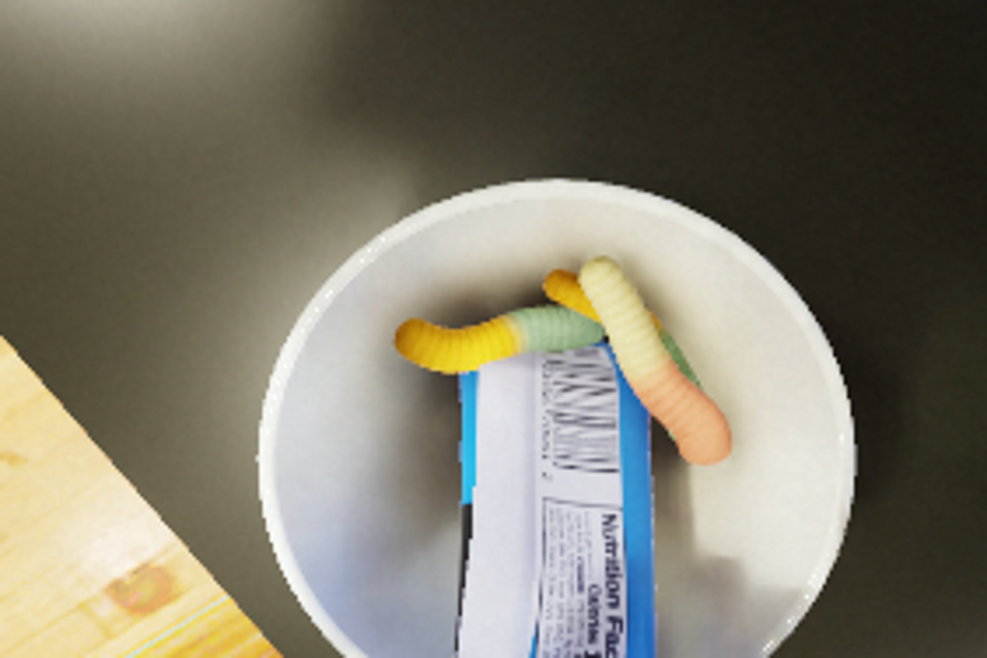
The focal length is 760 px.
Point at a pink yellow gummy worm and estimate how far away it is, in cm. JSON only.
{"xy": [684, 400], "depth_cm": 17.5}
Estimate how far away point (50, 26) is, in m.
0.18
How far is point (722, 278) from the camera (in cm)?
15.1
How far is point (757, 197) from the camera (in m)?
0.20
